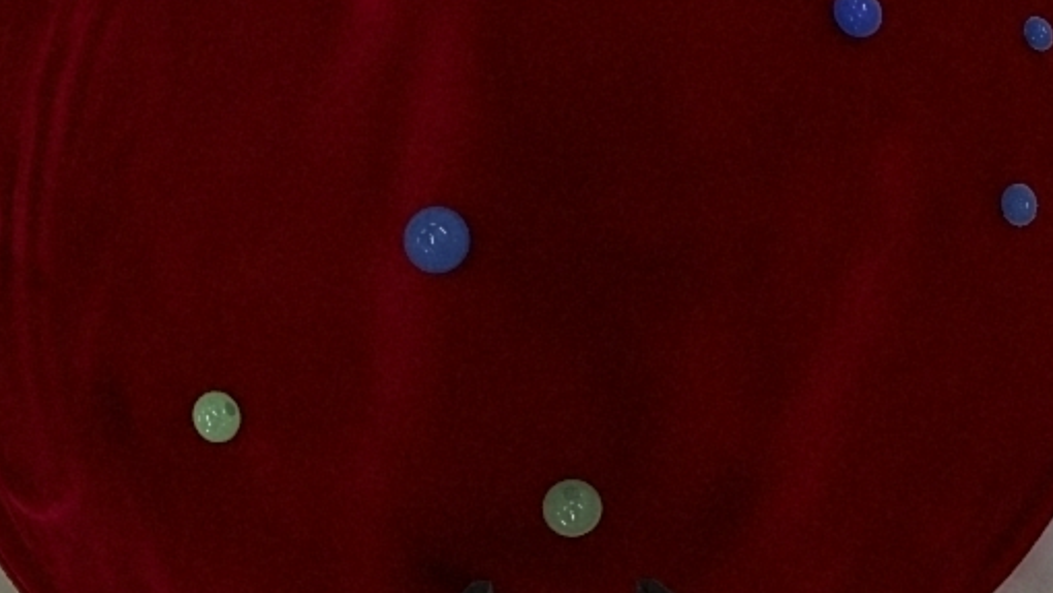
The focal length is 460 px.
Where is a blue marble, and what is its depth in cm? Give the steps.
Position in the image: (428, 248)
Edges: (436, 206), (436, 272)
Size in pixels = 272 - 206 = 66 px
Actual size ≈ 1.3 cm
Distance = focal length · actual size / size in pixels = 460 · 1.3 / 66 = 9.1 cm
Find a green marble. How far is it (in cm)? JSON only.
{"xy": [562, 503], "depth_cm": 9.2}
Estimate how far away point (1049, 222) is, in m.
0.093
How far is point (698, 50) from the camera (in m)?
0.094
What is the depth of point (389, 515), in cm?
10.5
